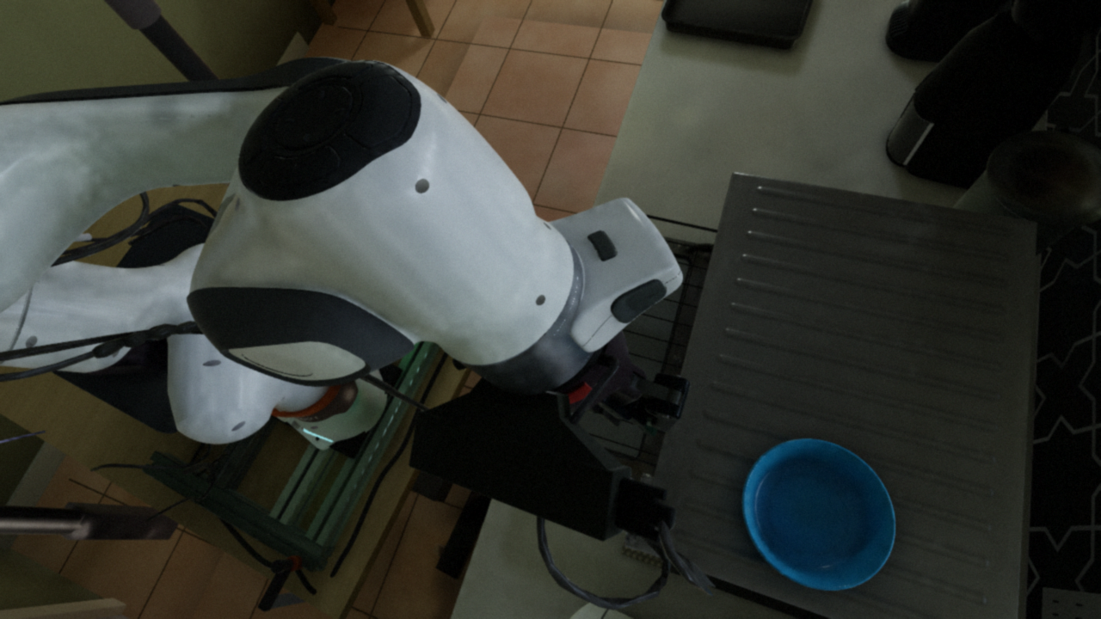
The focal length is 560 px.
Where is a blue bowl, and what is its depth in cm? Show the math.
Position in the image: (822, 511)
Edge pixels: (769, 563), (868, 465)
Size in pixels = sqrt((868 - 769)^2 + (563 - 465)^2) = 139 px
True size ≈ 11.6 cm
Depth = focal length * true size / size in pixels = 560 * 11.6 / 139 = 46.7 cm
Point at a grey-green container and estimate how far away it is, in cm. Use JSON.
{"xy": [1040, 186], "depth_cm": 64.8}
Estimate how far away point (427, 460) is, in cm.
33.2
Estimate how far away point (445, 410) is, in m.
0.334
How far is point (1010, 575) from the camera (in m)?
0.453
